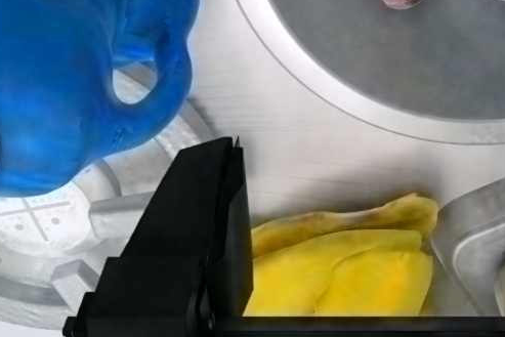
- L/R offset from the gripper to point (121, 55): left by 0.067 metres
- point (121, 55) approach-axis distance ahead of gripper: 0.062 metres
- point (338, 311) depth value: 0.284 metres
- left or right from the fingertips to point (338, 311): left
